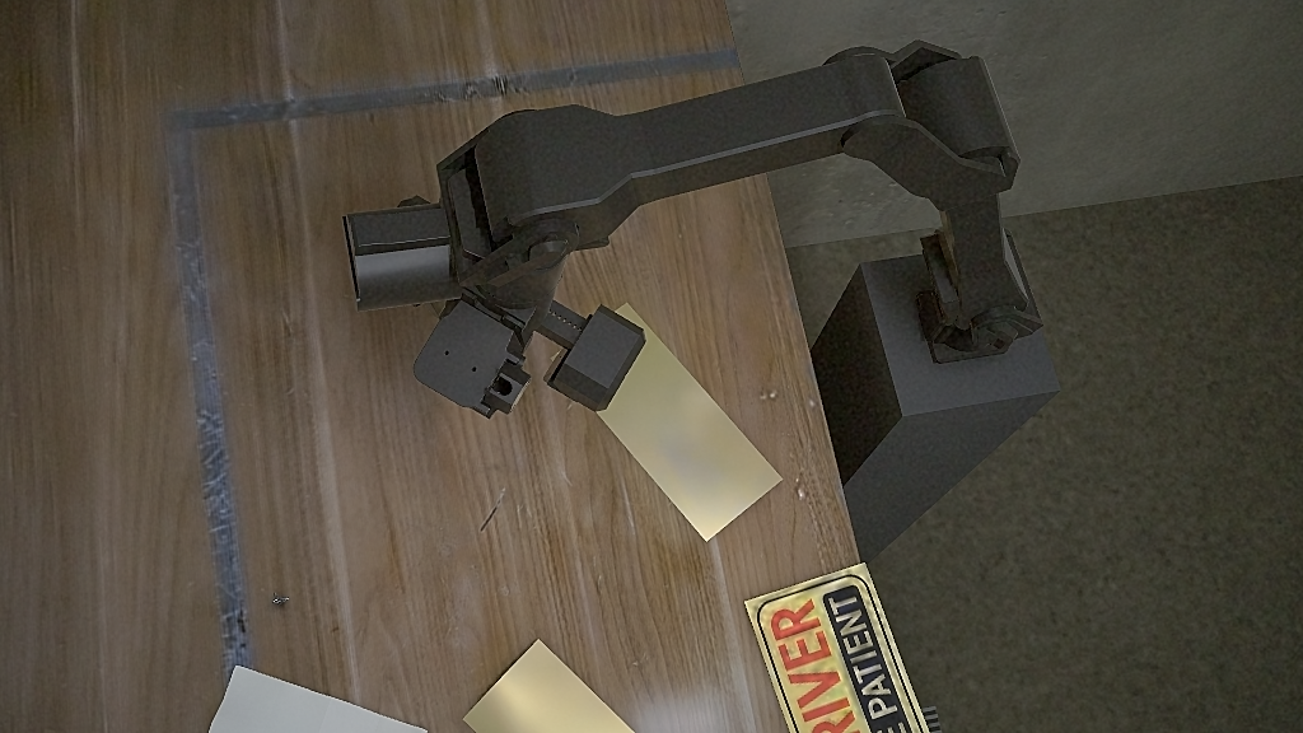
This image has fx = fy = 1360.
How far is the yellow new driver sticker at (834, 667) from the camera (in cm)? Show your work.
Physical span ≈ 10.0 cm
Edge pixels: (775, 688), (895, 646)
Span in pixels = √((895 - 775)² + (688 - 646)²) = 127 px
Depth = focal length × physical span / span in pixels = 1360 × 10.0 / 127 = 107.1 cm
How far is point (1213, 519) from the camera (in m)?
2.04
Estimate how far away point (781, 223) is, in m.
2.05
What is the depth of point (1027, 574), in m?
1.98
